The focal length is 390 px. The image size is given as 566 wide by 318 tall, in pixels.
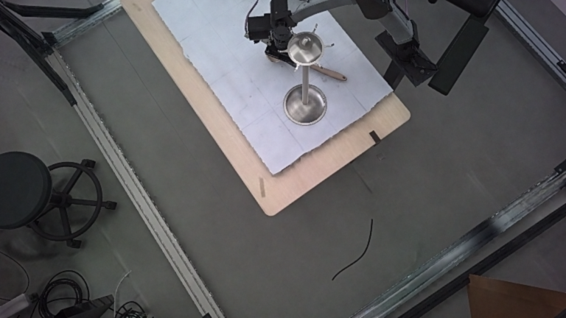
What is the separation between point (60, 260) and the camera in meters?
1.86

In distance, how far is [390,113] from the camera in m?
1.31

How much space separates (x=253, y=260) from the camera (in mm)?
1837

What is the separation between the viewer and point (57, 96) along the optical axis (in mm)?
2042

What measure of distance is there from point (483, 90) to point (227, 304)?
165.6cm

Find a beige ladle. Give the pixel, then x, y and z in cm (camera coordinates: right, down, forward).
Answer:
(333, 73), at (17.1, -28.8, 131.1)

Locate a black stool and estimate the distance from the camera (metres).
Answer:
(18,203), 1.467 metres

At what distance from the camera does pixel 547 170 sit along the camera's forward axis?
6.190 ft

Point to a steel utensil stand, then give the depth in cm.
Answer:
(301, 51), 92.1 cm

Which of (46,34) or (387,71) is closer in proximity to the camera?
(387,71)

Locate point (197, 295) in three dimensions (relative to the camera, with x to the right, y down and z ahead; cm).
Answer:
(-39.0, 62.6, 177.4)

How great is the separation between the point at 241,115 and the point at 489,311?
4.193ft

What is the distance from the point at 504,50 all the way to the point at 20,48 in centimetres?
258.7

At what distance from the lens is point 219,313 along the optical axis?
1.75 m

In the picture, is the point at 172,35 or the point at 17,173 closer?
the point at 172,35

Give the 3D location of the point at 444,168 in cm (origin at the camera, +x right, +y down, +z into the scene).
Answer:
(79.4, 4.9, 190.3)

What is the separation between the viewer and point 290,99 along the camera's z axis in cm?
130.5

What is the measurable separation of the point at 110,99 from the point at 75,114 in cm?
19.4

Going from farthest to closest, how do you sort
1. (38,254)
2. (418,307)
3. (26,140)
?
(26,140), (38,254), (418,307)

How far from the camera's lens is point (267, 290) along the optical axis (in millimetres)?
1808
